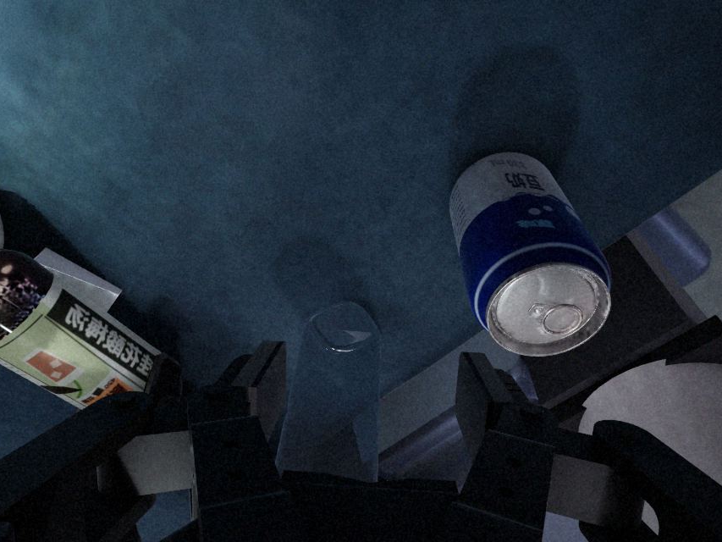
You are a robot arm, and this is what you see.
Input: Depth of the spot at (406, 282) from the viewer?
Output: 0.358 metres.
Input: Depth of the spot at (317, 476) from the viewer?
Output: 0.087 metres.
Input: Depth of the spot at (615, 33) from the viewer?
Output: 0.256 metres.
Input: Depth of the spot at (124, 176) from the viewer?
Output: 0.317 metres.
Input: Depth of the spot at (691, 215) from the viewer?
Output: 1.166 metres.
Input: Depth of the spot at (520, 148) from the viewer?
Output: 0.295 metres.
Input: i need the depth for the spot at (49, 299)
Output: 0.313 metres.
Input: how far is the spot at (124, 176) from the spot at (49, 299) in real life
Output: 0.092 metres.
